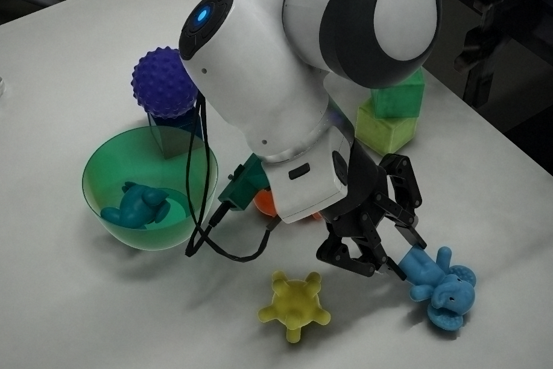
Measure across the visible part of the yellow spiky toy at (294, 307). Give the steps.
Physical size ≈ 6.6 cm
Opposite edges: (293, 342), (295, 279)
Size in the image = √((295 − 293)² + (342 − 279)²) = 63 px
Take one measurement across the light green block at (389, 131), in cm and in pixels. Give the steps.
Physical size ≈ 7.4 cm
Opposite edges: (357, 117), (408, 140)
Size in the image = √((408 − 357)² + (140 − 117)²) = 56 px
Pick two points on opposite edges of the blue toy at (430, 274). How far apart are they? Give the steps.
Physical size ≈ 8.5 cm
Opposite edges: (408, 251), (467, 311)
Size in the image = √((467 − 408)² + (311 − 251)²) = 84 px
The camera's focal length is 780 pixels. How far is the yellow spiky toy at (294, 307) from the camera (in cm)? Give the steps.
Distance from the camera = focal length × physical size / size in the image = 780 × 6.6 / 63 = 81.7 cm
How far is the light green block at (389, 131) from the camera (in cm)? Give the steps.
Distance from the camera = focal length × physical size / size in the image = 780 × 7.4 / 56 = 103.1 cm
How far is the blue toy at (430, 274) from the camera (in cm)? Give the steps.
Distance from the camera = focal length × physical size / size in the image = 780 × 8.5 / 84 = 78.9 cm
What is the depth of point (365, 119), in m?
0.970
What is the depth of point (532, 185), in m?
0.946
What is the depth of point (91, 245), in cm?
90.9
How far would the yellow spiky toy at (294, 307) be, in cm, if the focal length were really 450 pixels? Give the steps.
Distance from the camera = focal length × physical size / size in the image = 450 × 6.6 / 63 = 47.1 cm
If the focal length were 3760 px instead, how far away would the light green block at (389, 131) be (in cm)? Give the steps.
Distance from the camera = focal length × physical size / size in the image = 3760 × 7.4 / 56 = 496.9 cm
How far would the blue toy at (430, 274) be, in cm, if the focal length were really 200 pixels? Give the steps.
Distance from the camera = focal length × physical size / size in the image = 200 × 8.5 / 84 = 20.2 cm
